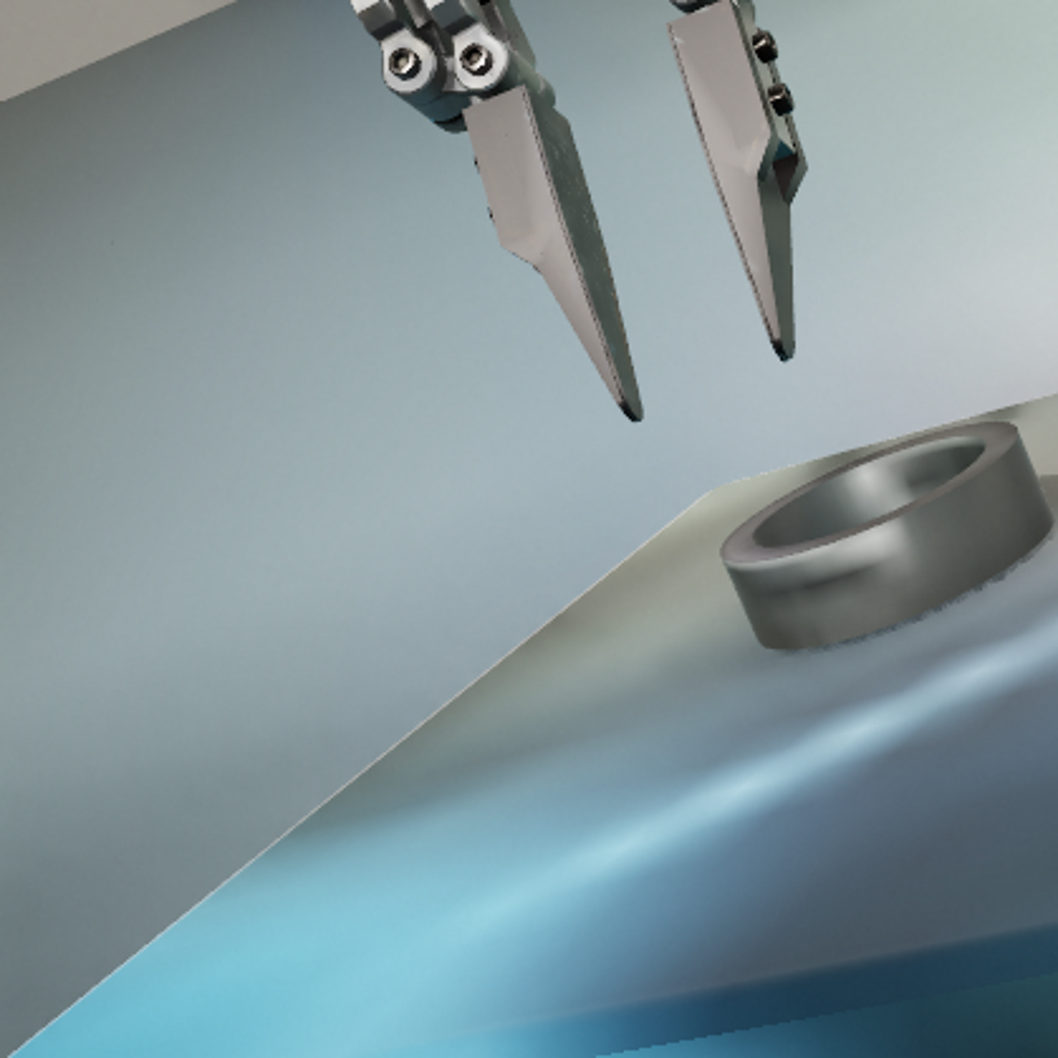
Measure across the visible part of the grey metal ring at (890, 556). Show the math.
Physical size ≈ 5.2 cm
Opposite edges: (740, 601), (1034, 473)
Apparent size = √((1034 - 740)² + (601 - 473)²) = 321 px
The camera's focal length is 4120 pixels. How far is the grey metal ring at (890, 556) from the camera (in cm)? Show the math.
Depth = focal length × physical size / apparent size = 4120 × 5.2 / 321 = 66.7 cm
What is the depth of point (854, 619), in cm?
65.0
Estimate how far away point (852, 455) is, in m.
0.781
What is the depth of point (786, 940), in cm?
52.5
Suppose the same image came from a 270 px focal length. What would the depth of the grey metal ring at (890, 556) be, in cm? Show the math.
Depth = focal length × physical size / apparent size = 270 × 5.2 / 321 = 4.4 cm
